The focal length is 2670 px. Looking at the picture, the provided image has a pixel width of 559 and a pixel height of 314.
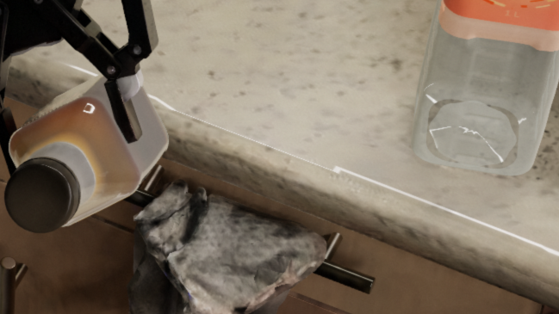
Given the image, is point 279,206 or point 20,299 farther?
point 20,299

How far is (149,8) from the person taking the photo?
1.514 meters

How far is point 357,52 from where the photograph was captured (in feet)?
5.882

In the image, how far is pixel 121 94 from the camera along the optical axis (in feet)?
4.968

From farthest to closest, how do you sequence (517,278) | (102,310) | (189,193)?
(102,310)
(189,193)
(517,278)

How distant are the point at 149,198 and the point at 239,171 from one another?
0.285 feet

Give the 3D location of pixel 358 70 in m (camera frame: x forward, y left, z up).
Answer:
(1.782, -0.053, 0.057)

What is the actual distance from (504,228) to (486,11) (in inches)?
6.47

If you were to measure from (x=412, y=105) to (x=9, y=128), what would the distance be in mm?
341

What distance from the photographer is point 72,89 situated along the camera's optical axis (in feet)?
5.256

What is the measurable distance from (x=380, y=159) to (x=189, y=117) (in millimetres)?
127

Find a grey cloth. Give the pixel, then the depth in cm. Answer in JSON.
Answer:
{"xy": [232, 284], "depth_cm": 176.7}

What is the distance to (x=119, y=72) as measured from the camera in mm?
1505

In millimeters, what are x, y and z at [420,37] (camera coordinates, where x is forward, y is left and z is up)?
(1808, -96, 81)

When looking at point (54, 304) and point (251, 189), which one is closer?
point (251, 189)

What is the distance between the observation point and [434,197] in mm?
1720

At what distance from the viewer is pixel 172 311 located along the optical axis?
181.3 cm

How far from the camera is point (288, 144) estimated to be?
5.692ft
